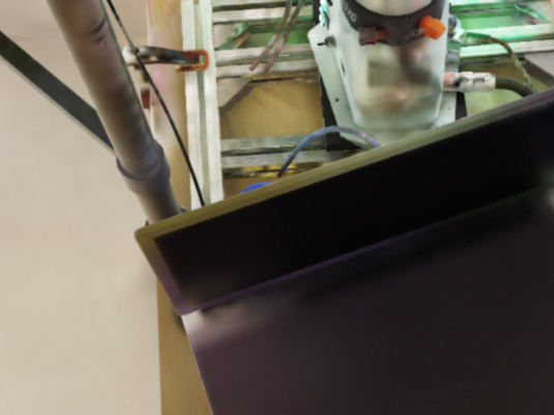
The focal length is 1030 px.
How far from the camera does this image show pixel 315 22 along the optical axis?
4.182 ft

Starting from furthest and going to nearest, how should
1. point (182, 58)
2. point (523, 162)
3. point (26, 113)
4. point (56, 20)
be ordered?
point (26, 113) > point (182, 58) > point (523, 162) > point (56, 20)

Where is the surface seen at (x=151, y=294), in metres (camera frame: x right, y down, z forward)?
(-0.246, 0.169, 2.021)

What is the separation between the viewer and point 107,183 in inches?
82.67

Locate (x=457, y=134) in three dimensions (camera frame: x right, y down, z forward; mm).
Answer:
(134, -54, 765)

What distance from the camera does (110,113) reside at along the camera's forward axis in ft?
2.835

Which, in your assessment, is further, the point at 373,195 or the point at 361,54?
the point at 361,54

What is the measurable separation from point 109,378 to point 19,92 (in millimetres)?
641

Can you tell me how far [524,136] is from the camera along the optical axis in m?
0.823

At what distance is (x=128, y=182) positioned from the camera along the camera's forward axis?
3.308 ft

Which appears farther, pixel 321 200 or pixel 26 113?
pixel 26 113

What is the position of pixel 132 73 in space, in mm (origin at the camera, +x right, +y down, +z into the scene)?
(-304, -283, 2178)

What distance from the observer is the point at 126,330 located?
6.560ft

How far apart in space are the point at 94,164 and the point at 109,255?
19.9 centimetres

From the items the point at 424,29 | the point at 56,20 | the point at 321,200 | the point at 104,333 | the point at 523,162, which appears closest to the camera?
the point at 56,20

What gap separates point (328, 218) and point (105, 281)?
1.254 meters

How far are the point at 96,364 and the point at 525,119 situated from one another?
1.359 meters

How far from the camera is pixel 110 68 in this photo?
31.43 inches

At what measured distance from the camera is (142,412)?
1947mm

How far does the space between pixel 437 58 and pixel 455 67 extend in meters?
0.045

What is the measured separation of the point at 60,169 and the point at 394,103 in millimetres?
1101

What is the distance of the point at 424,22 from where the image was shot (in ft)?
3.686

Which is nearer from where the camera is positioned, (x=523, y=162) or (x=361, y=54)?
(x=523, y=162)
